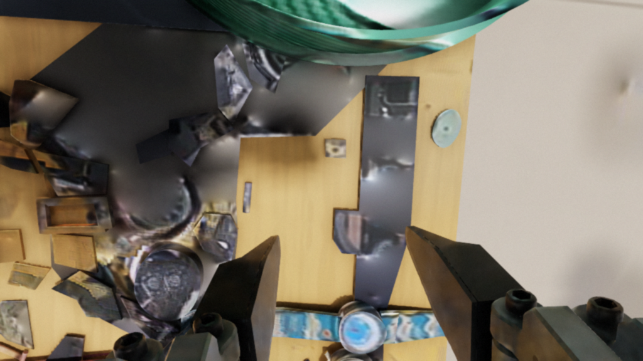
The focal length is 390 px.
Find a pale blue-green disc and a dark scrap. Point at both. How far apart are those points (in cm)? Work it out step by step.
Pale blue-green disc: at (442, 129), depth ~ 22.1 cm
Dark scrap: at (106, 303), depth ~ 21.8 cm
Offset across the image ~ 21.3 cm
Depth offset = 22.1 - 21.8 = 0.3 cm
Distance = sqrt(offset across the image**2 + depth offset**2) = sqrt(21.3**2 + 0.3**2) = 21.3 cm
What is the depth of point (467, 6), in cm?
20.5
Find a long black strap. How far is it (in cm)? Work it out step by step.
Pixel: (363, 237)
Edges: (367, 303), (381, 75)
Apparent size = sqrt((381 - 367)**2 + (303 - 75)**2) = 228 px
True size ~ 13.4 cm
Depth = focal length * true size / apparent size = 390 * 13.4 / 228 = 22.9 cm
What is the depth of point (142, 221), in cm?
21.5
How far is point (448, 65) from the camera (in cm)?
21.7
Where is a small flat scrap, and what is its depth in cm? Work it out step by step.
Pixel: (25, 276)
Edges: (26, 288), (31, 264)
Apparent size = sqrt((31 - 26)**2 + (288 - 264)**2) = 25 px
True size ~ 1.4 cm
Depth = focal length * true size / apparent size = 390 * 1.4 / 25 = 21.8 cm
